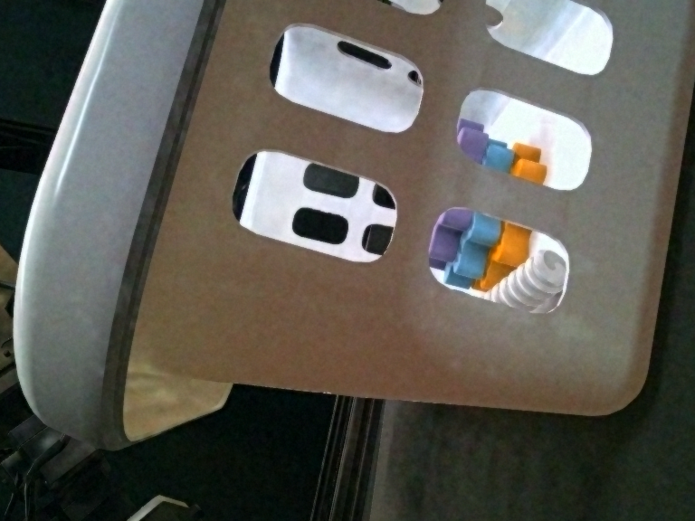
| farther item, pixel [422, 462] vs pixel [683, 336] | pixel [422, 462] |
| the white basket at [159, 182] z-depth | 11.1 cm |
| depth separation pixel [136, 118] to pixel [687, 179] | 4.3 cm |
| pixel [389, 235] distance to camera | 56.0 cm |
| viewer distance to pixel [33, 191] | 85.7 cm |
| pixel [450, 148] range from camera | 13.7 cm |
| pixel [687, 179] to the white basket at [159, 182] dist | 11.0 cm |
